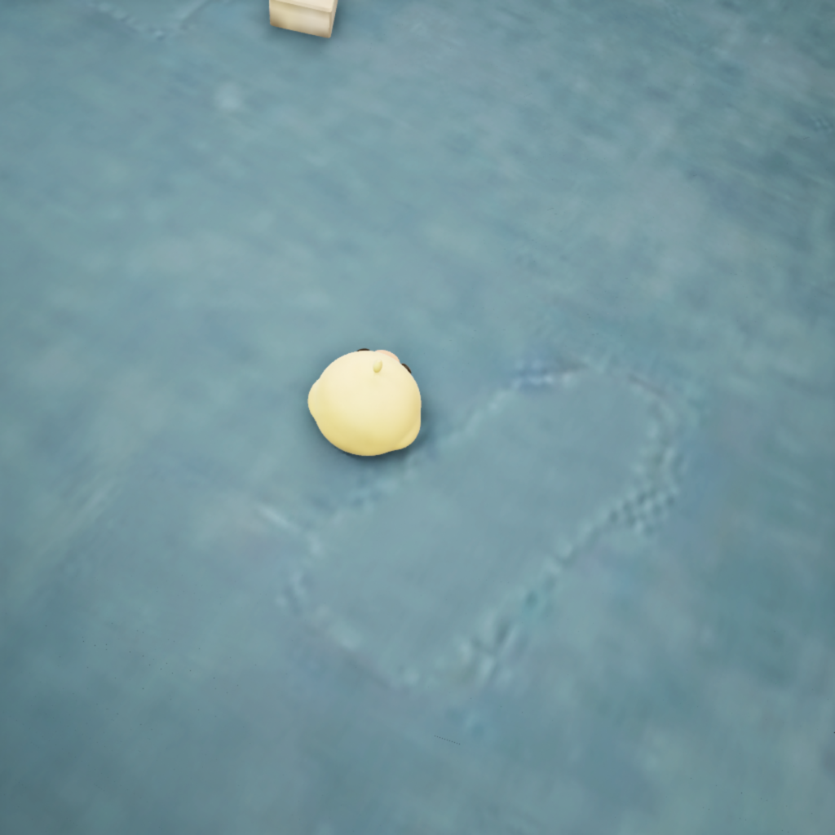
<question>From this photo, how wide is the small yellow toy? Answer in a sentence.</question>
<answer>The width of the small yellow toy is 3.3cm.</answer>
